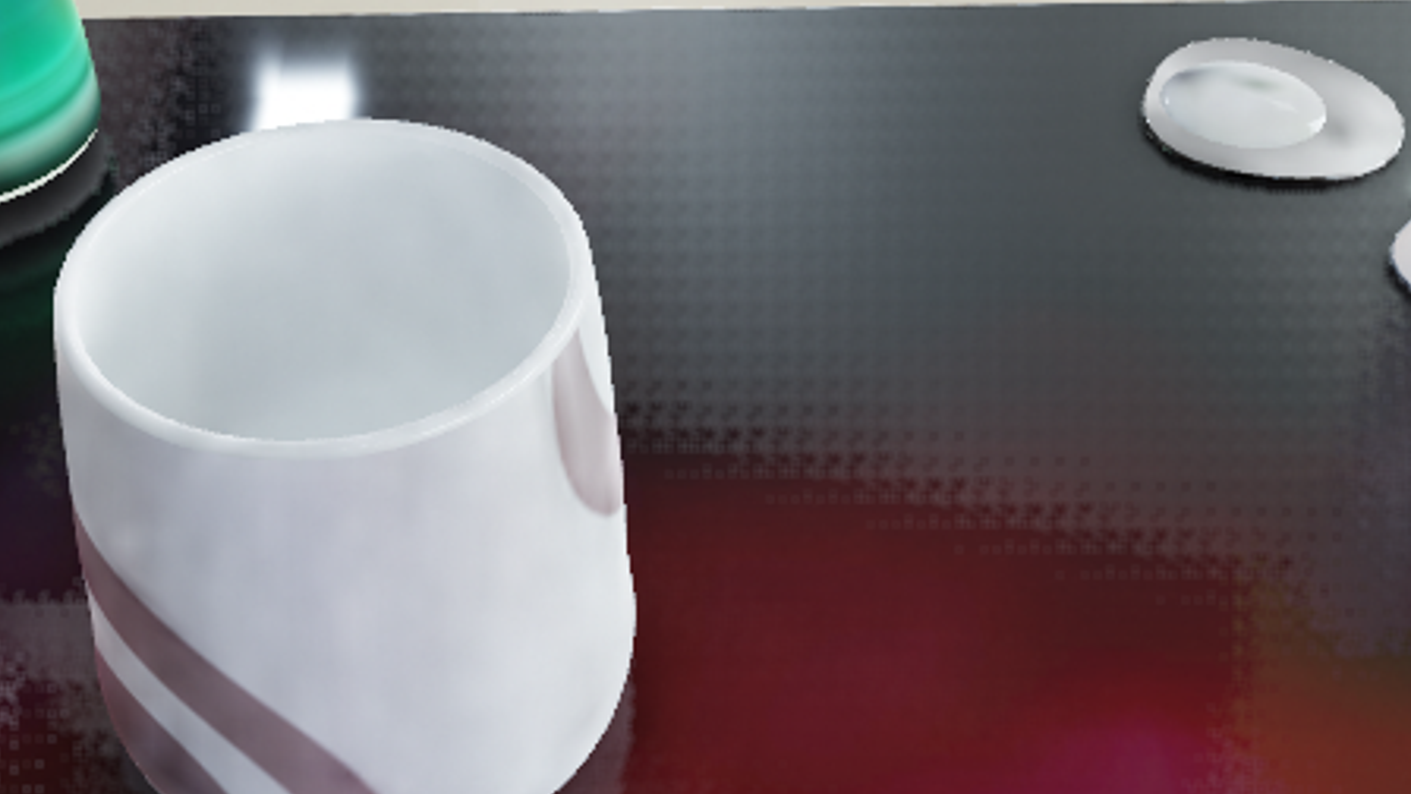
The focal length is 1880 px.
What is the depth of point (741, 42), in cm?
50.1
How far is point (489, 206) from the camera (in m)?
0.318
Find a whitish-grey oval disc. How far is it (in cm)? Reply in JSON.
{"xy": [1311, 99], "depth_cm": 46.1}
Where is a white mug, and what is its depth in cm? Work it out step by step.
Location: (319, 650)
Opposite edges: (75, 527), (619, 459)
Size in pixels = sqrt((619 - 75)**2 + (527 - 459)**2) = 548 px
True size ~ 8.5 cm
Depth = focal length * true size / size in pixels = 1880 * 8.5 / 548 = 29.2 cm
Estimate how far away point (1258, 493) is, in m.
0.368
